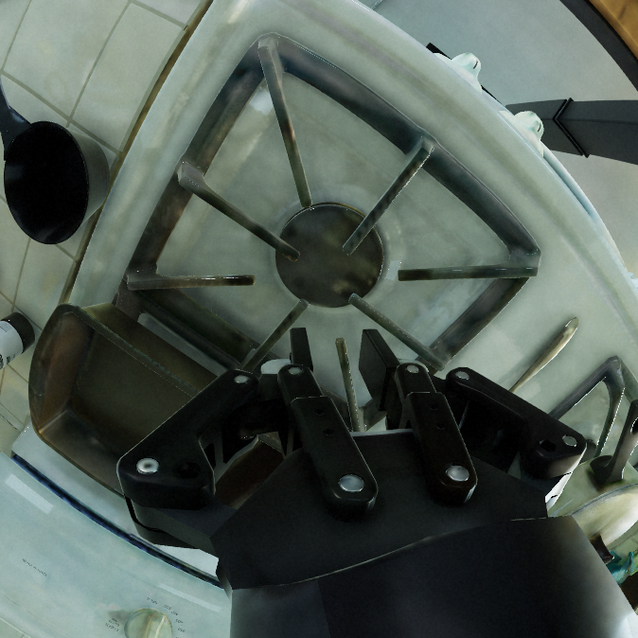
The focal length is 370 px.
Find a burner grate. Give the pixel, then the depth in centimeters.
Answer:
[185, 180], 22.1 centimeters

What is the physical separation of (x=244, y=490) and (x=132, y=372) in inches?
5.73

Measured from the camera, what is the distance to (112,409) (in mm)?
330

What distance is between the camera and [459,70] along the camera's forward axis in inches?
9.20

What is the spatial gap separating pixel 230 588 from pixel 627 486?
39.3 centimetres

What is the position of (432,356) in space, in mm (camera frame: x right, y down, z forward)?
(85, 28, 272)

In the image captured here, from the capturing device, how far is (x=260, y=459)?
30.6 cm

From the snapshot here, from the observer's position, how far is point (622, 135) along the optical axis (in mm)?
397

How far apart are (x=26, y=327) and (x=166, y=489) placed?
367mm

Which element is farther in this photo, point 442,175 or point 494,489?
point 442,175

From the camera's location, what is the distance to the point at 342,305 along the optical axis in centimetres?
29.6

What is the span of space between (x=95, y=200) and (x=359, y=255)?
0.199 m

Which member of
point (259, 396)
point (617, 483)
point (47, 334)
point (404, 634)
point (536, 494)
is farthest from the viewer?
point (617, 483)

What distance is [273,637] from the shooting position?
0.134ft

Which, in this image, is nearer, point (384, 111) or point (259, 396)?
point (259, 396)

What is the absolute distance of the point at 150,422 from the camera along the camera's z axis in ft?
1.087

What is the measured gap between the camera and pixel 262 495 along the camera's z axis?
0.260 ft

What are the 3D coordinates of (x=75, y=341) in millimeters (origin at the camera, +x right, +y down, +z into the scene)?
(-202, 22, 266)
